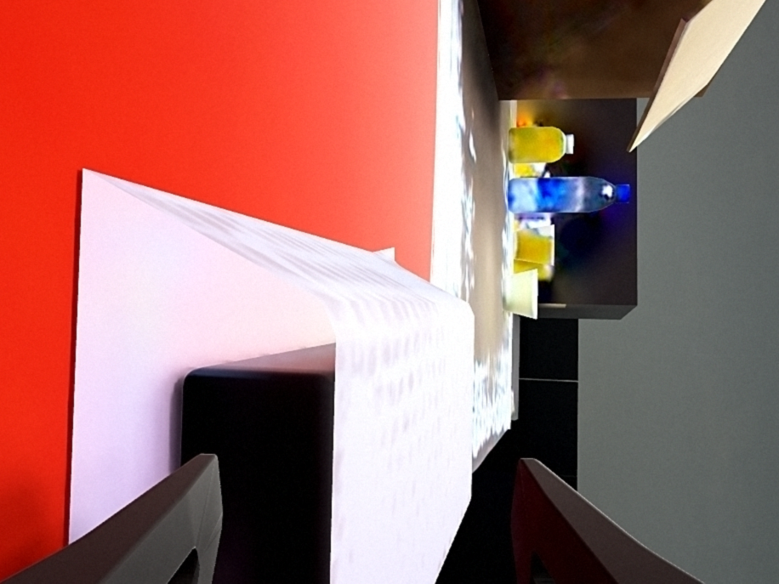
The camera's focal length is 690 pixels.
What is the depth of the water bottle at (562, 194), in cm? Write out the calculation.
True span ~ 20.4 cm
Edge pixels: (507, 195), (629, 193)
Apparent span = sqrt((629 - 507)**2 + (195 - 193)**2) = 122 px
Depth = focal length * true span / apparent span = 690 * 20.4 / 122 = 115.4 cm
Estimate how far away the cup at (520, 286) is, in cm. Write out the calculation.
True span ~ 6.7 cm
Edge pixels: (520, 272), (520, 314)
Apparent span = 314 - 272 = 42 px
Depth = focal length * true span / apparent span = 690 * 6.7 / 42 = 110.1 cm
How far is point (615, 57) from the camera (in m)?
0.821
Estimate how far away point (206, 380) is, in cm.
14.4
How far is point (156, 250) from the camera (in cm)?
14.0
